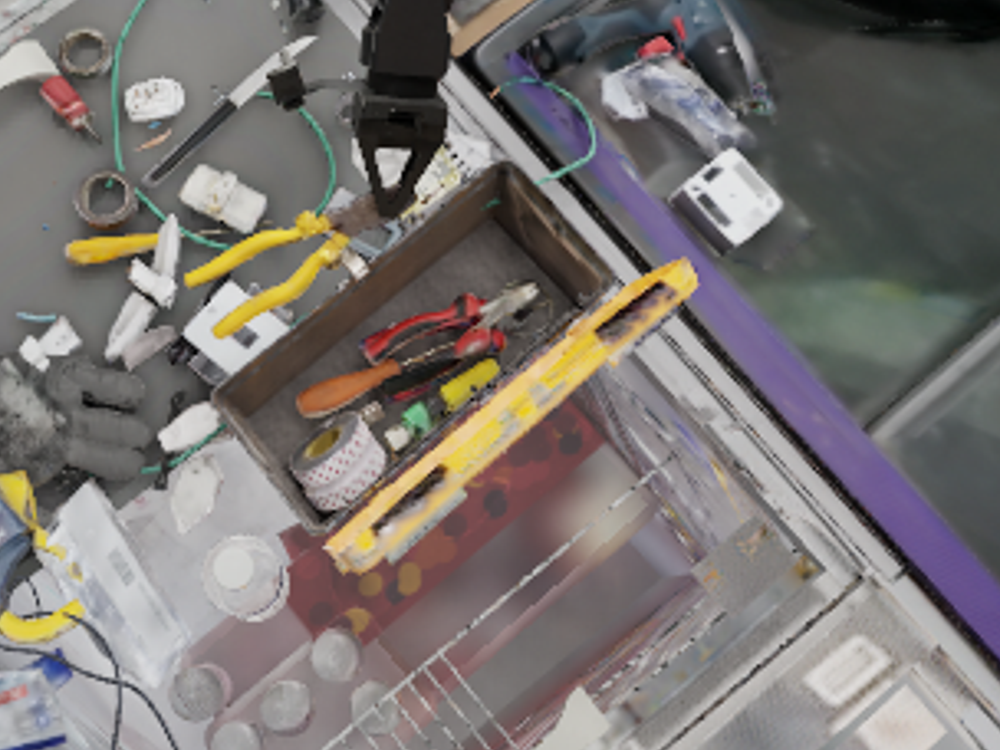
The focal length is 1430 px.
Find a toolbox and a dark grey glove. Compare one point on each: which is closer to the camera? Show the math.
Toolbox: pixel (416, 501), depth ≈ 100.1 cm
Dark grey glove: pixel (41, 429), depth ≈ 128.5 cm
Compare the depths: 100.1 < 128.5
Answer: toolbox
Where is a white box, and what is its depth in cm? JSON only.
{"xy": [728, 205], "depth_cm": 136.2}
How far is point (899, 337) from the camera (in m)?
1.374
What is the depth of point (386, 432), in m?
1.272
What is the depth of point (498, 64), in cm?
141.8
